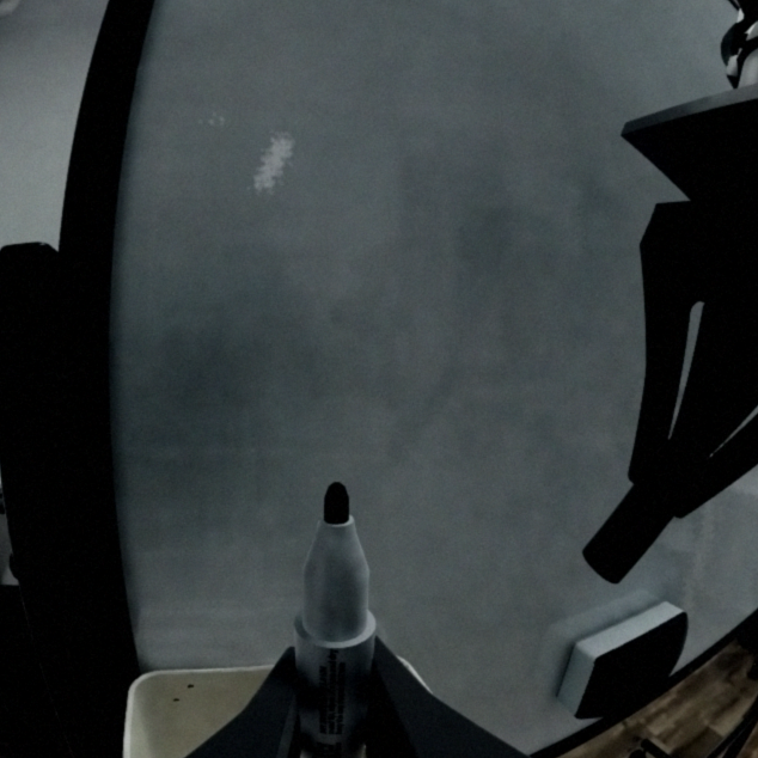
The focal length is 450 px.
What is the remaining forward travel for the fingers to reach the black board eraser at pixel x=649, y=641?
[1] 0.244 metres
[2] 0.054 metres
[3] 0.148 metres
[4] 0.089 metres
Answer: 4
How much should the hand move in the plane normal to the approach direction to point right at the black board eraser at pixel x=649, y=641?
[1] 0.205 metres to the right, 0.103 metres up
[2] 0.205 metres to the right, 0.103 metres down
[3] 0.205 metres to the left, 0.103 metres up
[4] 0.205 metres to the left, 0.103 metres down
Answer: 2
